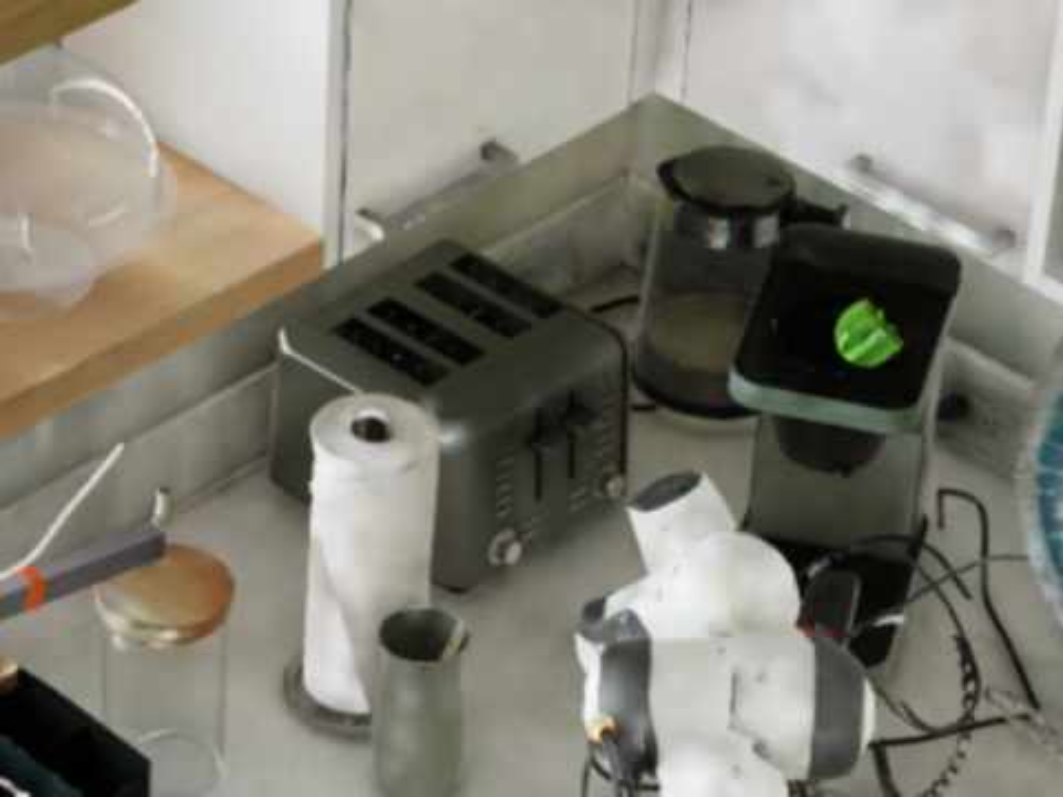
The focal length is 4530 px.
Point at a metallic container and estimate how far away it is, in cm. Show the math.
Location: (424, 691)
Edges: (376, 700), (464, 703)
Apparent span = √((464 - 376)² + (703 - 700)²) = 88 px
Physical span ≈ 7.8 cm
Distance = focal length × physical span / apparent span = 4530 × 7.8 / 88 = 401.5 cm
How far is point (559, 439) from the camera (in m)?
4.261
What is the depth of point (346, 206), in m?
3.836
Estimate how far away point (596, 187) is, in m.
4.715
